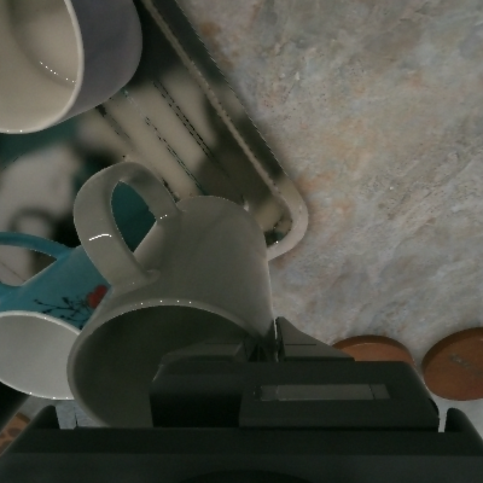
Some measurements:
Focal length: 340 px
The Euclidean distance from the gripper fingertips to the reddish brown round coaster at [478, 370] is 310 millimeters.
